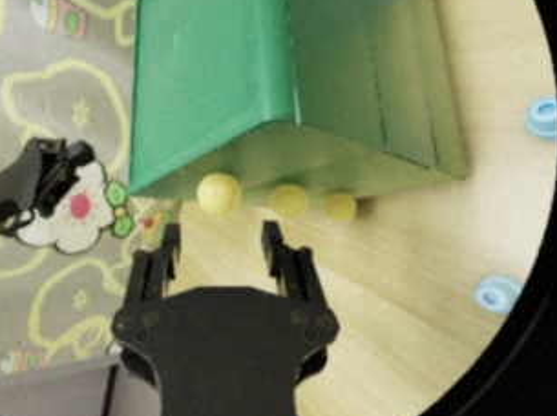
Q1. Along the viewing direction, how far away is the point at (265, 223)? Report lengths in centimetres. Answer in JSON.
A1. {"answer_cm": 17.4}

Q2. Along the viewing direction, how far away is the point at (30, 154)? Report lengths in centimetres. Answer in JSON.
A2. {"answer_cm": 24.4}

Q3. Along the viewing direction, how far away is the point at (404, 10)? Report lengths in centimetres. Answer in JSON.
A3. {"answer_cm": 24.1}

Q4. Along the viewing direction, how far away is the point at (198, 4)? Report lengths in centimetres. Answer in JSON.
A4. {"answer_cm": 17.3}

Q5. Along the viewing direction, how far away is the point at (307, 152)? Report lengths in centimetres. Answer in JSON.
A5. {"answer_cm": 16.6}

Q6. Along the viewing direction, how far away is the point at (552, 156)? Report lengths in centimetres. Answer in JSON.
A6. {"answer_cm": 25.5}

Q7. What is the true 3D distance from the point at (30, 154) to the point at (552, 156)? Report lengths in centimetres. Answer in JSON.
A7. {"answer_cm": 44.3}

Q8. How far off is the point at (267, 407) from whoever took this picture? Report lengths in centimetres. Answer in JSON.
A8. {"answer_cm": 9.4}

